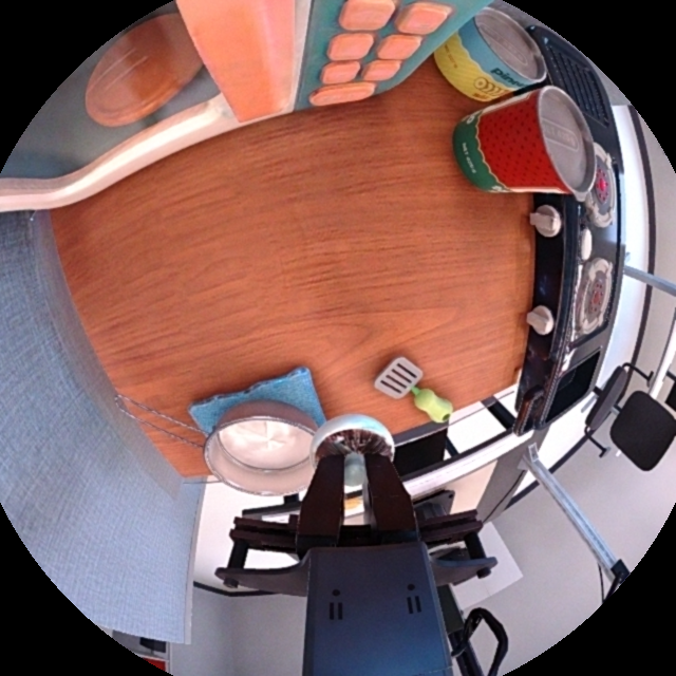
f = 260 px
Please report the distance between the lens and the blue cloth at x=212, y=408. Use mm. Somewhere near 177 mm.
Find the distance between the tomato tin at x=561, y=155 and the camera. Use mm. Maybe 78 mm.
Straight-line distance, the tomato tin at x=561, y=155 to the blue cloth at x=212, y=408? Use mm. roughly 285 mm
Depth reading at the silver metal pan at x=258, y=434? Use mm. 194 mm from the camera.
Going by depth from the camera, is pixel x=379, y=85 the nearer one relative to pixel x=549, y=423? Yes.
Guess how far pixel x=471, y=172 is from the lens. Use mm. Depth: 137 mm.
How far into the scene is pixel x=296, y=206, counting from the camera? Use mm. I'd estimate 141 mm.
